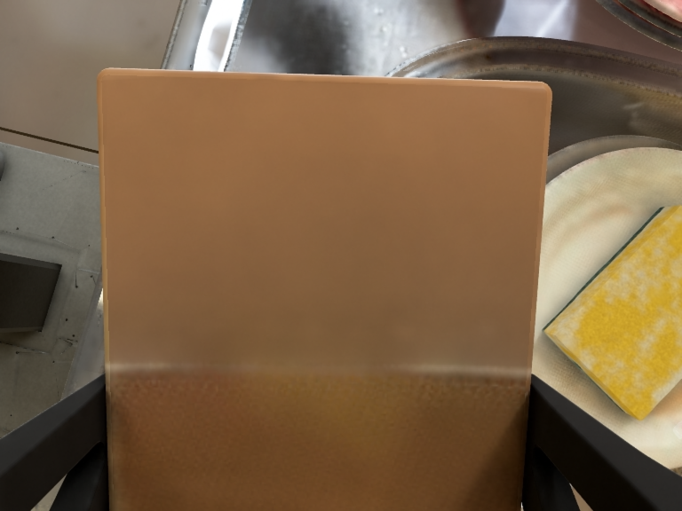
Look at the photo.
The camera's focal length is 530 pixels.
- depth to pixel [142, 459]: 10.3cm
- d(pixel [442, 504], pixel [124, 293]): 7.5cm
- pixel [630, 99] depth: 31.6cm
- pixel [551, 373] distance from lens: 32.8cm
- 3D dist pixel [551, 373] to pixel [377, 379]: 26.2cm
